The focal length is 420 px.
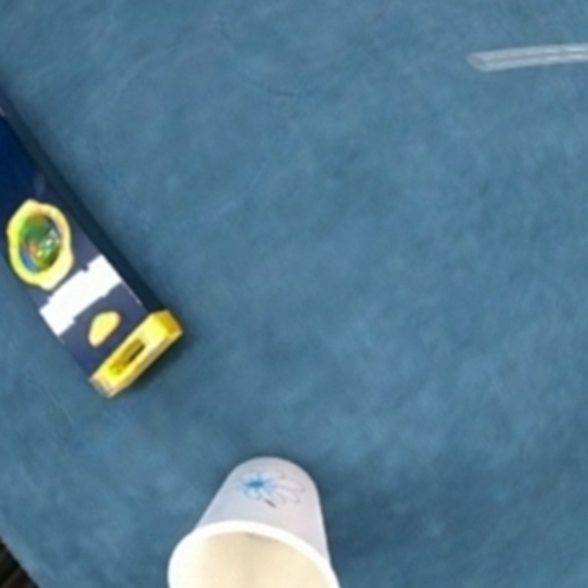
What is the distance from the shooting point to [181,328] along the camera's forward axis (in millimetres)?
205

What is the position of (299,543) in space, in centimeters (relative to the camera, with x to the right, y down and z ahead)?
(0.1, 8.5, 12.7)

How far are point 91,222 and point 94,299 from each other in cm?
4.1

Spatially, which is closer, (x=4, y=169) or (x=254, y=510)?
(x=254, y=510)

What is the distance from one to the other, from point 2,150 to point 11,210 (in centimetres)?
3.6

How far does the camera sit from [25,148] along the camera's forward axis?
0.607 ft

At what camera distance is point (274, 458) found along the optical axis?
0.21 m

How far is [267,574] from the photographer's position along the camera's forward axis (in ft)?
0.59

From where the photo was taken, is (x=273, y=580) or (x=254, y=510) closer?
(x=254, y=510)

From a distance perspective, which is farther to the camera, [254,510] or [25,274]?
[25,274]

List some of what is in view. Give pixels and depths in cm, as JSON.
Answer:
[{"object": "white paper cup", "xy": [259, 543], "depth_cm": 20.4}]

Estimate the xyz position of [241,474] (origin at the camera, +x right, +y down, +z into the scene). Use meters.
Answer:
(-0.026, 0.085, 0.188)

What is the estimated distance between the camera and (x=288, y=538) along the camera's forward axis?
0.13 metres

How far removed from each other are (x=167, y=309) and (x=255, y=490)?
0.321 feet

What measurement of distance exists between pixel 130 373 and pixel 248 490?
3.00 inches

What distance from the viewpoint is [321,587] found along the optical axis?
151mm

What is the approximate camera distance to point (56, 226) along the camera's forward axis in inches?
7.30

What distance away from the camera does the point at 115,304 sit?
18.5cm
